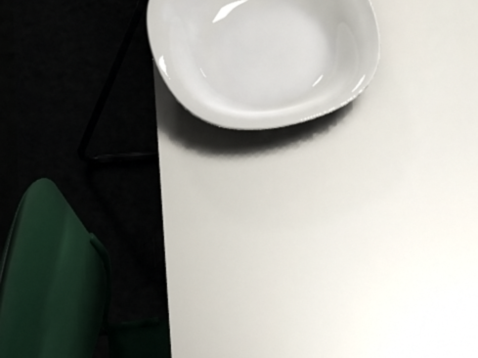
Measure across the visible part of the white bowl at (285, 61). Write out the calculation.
Physical size ≈ 21.2 cm
Edges: (154, 60), (372, 6)
Size in the image = √((372 − 154)² + (60 − 6)²) = 225 px
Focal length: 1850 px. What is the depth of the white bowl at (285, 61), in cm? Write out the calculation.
Depth = focal length × physical size / size in the image = 1850 × 21.2 / 225 = 174.3 cm
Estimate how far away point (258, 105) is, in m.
1.717
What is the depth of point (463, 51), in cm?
178.0
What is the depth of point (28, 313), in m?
1.631
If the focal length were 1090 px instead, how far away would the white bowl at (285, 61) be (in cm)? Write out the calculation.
Depth = focal length × physical size / size in the image = 1090 × 21.2 / 225 = 102.7 cm
